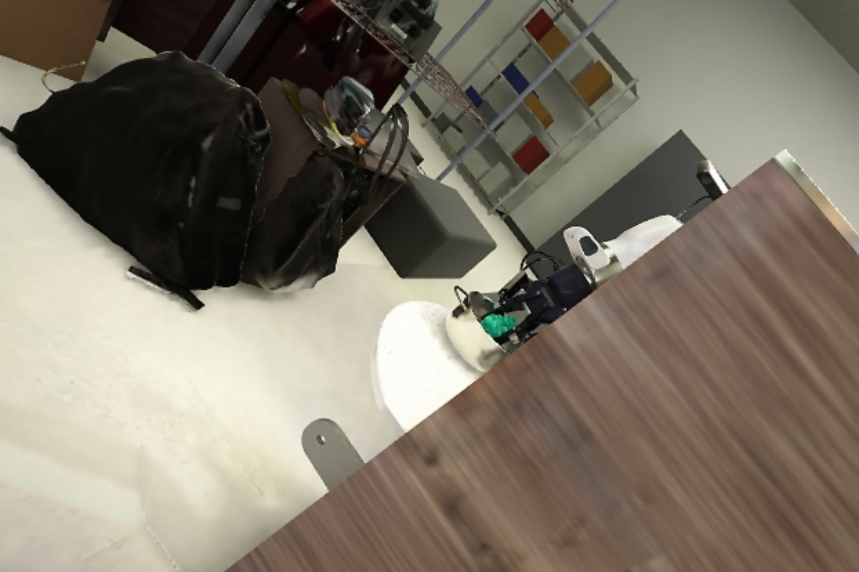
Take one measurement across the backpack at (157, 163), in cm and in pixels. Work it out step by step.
Real size: about 45.3 cm
Edges: (89, 225), (242, 87)
Size in pixels = sqrt((242 - 89)^2 + (225 - 87)^2) = 206 px
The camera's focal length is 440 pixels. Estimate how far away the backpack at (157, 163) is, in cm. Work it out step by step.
Distance = focal length * real size / size in pixels = 440 * 45.3 / 206 = 96.8 cm
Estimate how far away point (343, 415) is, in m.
1.21
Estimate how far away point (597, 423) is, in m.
0.40
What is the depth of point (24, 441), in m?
0.67
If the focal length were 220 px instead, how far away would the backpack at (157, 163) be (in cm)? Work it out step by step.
Distance = focal length * real size / size in pixels = 220 * 45.3 / 206 = 48.4 cm
